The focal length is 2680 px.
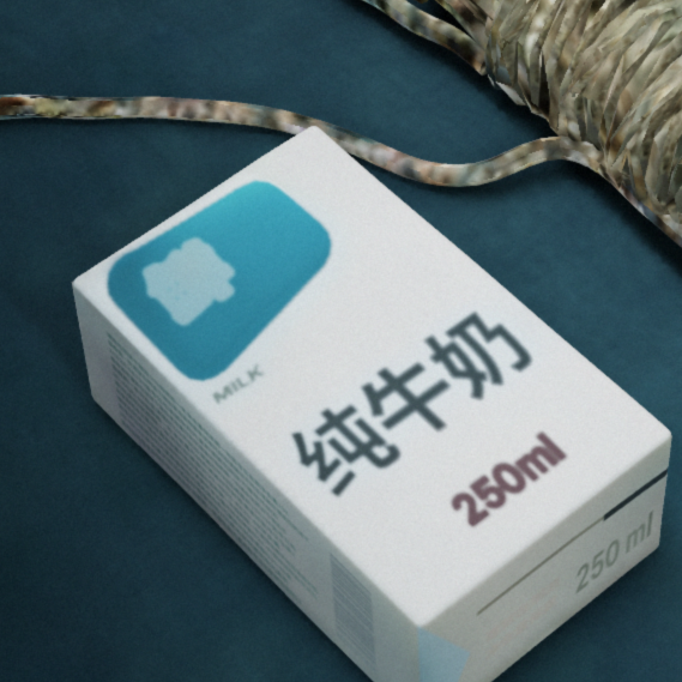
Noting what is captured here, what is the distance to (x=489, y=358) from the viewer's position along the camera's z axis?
52.1 centimetres

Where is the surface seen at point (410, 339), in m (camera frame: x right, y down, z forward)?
(0.014, 0.000, 0.524)

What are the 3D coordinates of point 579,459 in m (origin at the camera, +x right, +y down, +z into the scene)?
(0.045, 0.022, 0.506)

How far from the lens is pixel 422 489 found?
0.50m

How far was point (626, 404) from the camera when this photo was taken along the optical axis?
1.683 feet

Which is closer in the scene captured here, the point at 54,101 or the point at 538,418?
the point at 538,418

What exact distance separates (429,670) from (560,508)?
0.04 m

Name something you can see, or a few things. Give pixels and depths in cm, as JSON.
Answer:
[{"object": "beige rope", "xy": [675, 115], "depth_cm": 56.1}]

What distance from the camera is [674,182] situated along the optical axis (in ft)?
1.85

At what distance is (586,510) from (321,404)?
5.5cm

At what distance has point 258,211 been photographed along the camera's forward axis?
1.791 feet

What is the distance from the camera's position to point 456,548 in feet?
1.62

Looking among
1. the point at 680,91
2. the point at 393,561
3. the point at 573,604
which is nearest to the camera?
the point at 393,561

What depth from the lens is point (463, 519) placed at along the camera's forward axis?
1.636ft

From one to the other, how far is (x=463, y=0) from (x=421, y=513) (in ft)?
0.53

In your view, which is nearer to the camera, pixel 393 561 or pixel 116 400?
pixel 393 561

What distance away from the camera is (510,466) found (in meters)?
0.51

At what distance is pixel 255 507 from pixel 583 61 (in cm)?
13.1
